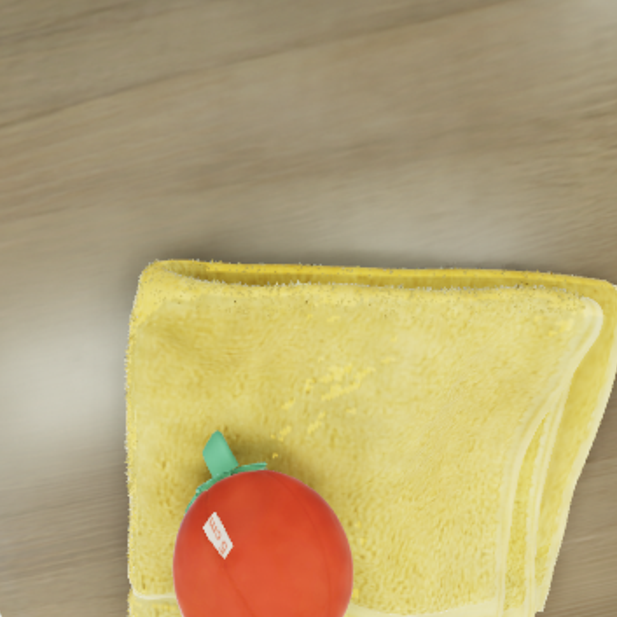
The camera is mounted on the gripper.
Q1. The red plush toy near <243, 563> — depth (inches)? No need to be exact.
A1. roughly 5 in

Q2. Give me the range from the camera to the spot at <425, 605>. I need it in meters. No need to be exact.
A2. roughly 0.18 m

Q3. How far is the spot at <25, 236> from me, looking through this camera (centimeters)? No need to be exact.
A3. roughly 15 cm

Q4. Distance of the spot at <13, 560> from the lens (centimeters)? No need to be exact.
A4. roughly 18 cm

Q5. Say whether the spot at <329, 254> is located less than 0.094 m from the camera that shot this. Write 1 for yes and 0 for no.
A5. 0

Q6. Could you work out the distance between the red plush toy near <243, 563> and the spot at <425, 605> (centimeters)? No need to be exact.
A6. roughly 10 cm

